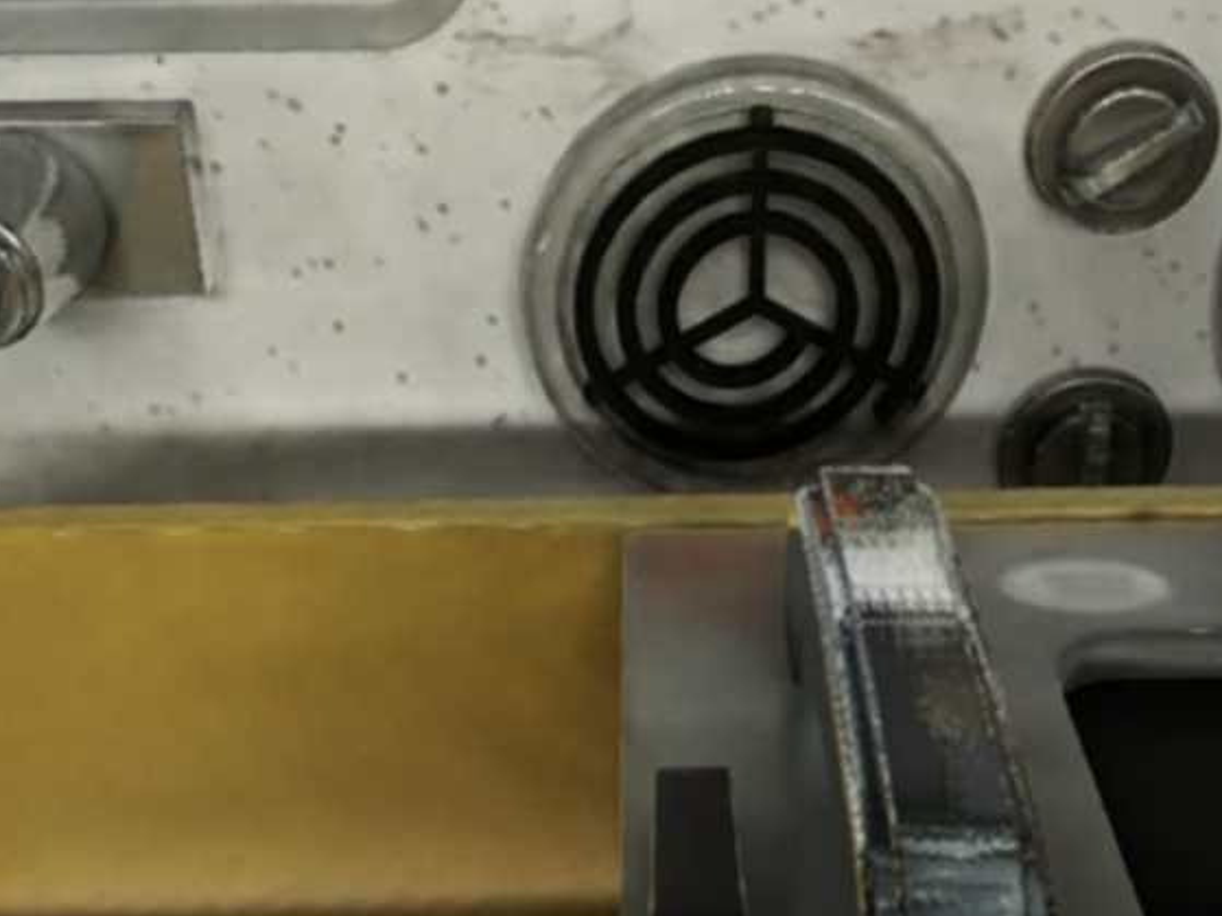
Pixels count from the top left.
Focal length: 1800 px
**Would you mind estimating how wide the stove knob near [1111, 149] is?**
Around 3.5 centimetres.

